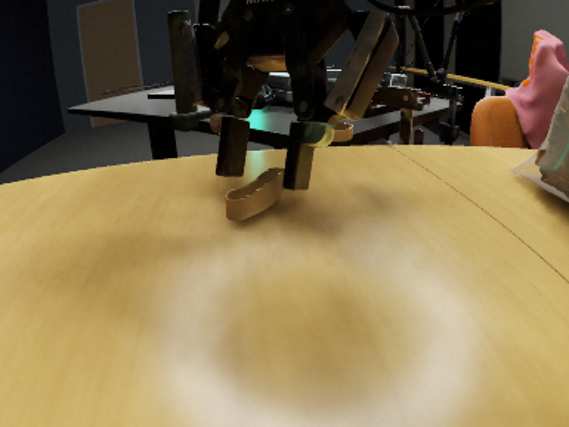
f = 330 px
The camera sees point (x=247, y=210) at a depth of 17.0 centimetres.
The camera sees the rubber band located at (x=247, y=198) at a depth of 16.7 centimetres.
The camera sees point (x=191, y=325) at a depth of 10.4 centimetres.
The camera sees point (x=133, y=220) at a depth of 17.1 centimetres.
